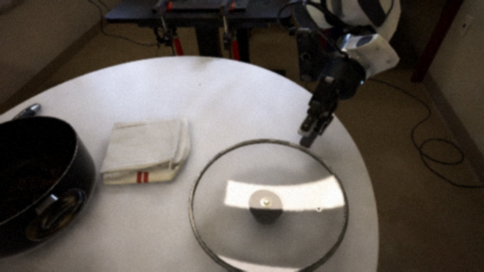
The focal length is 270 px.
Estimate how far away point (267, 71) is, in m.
0.766
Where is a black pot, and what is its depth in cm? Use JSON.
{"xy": [18, 236], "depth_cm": 38.4}
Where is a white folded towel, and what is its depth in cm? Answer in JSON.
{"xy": [142, 153], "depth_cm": 54.1}
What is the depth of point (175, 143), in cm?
54.5
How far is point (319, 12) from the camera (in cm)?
52.0
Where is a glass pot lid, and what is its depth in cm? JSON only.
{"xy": [269, 229], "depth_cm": 40.4}
